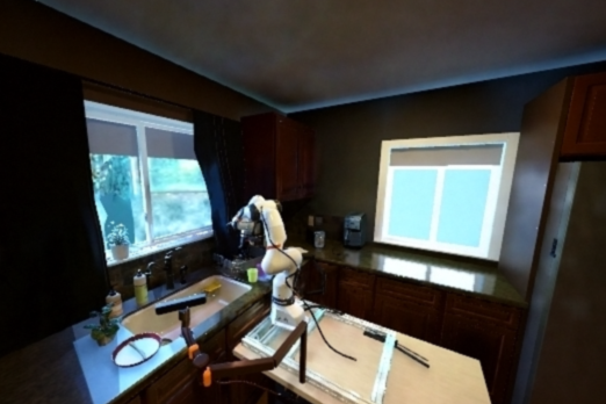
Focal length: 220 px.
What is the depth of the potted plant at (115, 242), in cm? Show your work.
True size: about 18.4 cm
Endpoints: (114, 228), (118, 259)
Apparent size = sqrt((118 - 114)^2 + (259 - 228)^2) = 31 px
Depth = focal length * true size / apparent size = 220 * 18.4 / 31 = 130.6 cm
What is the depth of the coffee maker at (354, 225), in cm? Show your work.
True size: about 39.2 cm
Endpoints: (352, 249), (356, 212)
Apparent size = sqrt((356 - 352)^2 + (249 - 212)^2) = 37 px
Depth = focal length * true size / apparent size = 220 * 39.2 / 37 = 233.1 cm
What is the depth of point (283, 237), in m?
1.225
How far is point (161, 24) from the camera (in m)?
1.144
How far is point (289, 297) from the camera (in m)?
1.234
